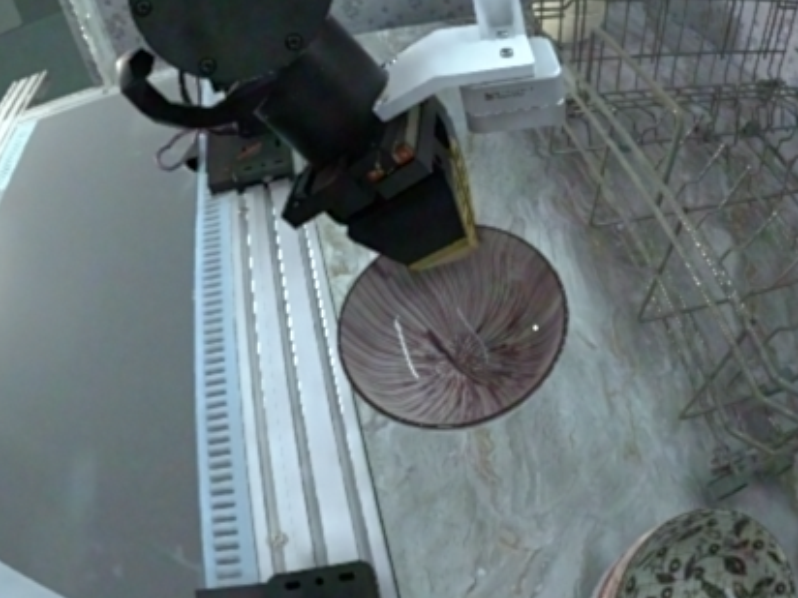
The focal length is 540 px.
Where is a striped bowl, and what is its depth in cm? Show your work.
Location: (512, 312)
Endpoints: (343, 370), (567, 297)
Size in pixels = sqrt((567 - 343)**2 + (370 - 297)**2) = 236 px
Physical size ~ 11.3 cm
Distance from the camera = focal length * physical size / size in pixels = 540 * 11.3 / 236 = 25.9 cm
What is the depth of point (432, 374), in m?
0.284
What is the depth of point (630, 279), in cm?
44.2
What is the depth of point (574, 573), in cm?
28.5
